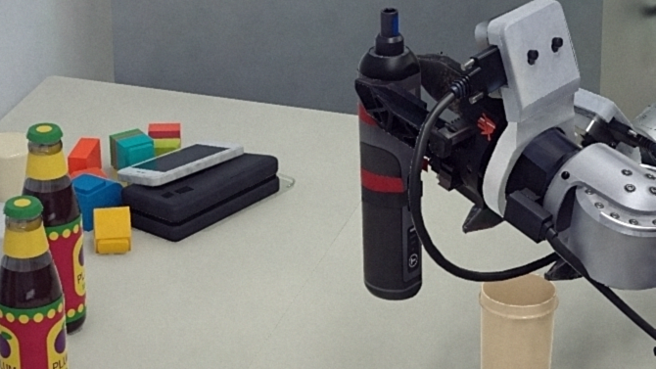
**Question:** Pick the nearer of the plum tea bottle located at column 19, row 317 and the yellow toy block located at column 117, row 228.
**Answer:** the plum tea bottle

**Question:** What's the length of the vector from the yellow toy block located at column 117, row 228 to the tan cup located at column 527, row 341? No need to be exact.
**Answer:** 0.5 m

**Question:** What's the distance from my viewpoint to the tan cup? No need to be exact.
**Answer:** 1.4 m

